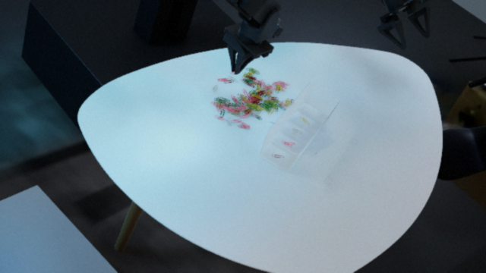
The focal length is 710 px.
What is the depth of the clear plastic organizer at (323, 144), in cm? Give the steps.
Real span ≈ 17.4 cm
Opposite edges: (281, 114), (342, 154)
Apparent span = √((342 - 281)² + (154 - 114)²) = 73 px
Depth = focal length × real span / apparent span = 710 × 17.4 / 73 = 169.2 cm
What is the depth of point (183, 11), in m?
2.10
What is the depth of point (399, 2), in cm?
181.0
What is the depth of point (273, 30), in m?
1.55
